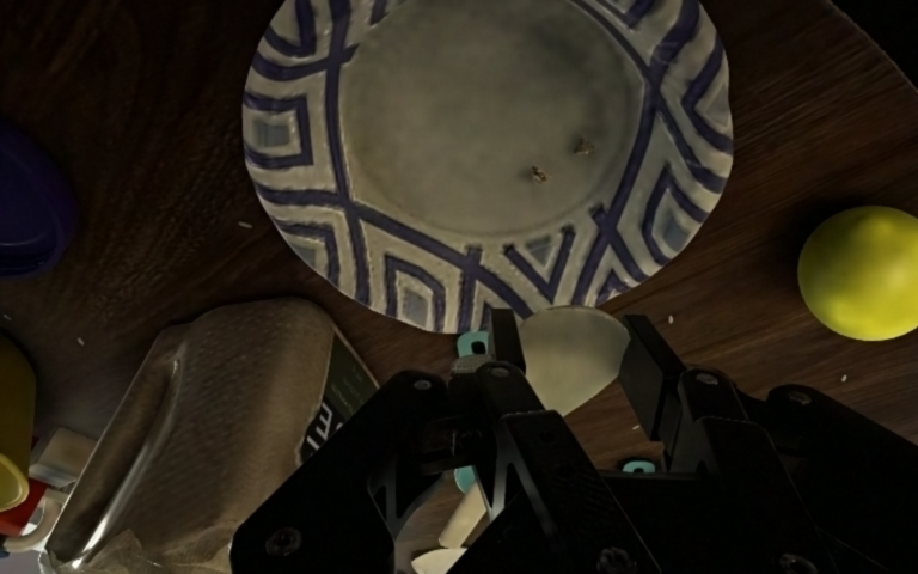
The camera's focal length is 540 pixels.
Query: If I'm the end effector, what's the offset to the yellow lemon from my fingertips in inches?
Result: 4.3 to the right / 0.2 up / 0.9 forward
